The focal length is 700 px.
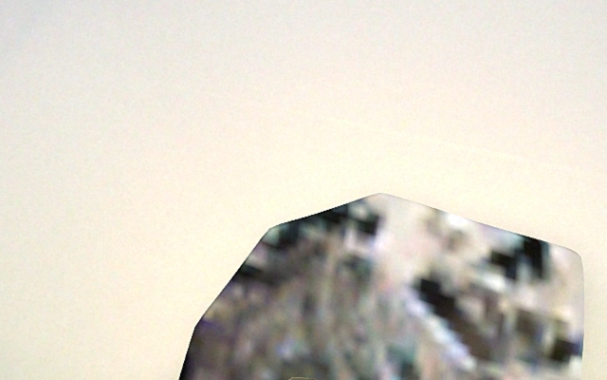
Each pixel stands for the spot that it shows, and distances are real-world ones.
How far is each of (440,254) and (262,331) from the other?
0.128 ft

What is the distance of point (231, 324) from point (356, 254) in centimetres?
2.9

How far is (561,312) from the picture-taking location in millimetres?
138

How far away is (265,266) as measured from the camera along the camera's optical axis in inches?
5.67

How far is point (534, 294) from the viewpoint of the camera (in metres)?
0.139

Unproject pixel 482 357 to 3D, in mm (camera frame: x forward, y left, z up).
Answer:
(134, -34, -32)

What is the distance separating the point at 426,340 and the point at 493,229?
0.029 meters

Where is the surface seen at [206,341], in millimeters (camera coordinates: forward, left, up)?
(138, 19, -30)

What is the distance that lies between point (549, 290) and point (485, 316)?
14mm

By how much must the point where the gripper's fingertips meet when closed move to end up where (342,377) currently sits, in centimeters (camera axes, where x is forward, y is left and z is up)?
(2.7, 0.5, -0.1)

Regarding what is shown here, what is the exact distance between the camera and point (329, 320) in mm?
138

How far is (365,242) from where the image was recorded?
145 mm

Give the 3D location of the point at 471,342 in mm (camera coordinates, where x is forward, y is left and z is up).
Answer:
(135, -32, -29)

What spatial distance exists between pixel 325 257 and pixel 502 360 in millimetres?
39

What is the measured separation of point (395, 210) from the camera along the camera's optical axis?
0.148 metres

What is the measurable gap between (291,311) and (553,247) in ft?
0.181

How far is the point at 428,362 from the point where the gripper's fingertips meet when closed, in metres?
0.030

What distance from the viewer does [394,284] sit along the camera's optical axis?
14.0 cm

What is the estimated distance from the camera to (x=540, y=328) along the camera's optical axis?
0.137 meters

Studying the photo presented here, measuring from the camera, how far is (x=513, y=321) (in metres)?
0.137

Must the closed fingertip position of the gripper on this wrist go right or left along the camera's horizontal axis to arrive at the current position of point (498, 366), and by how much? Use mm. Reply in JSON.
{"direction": "right", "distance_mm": 25}
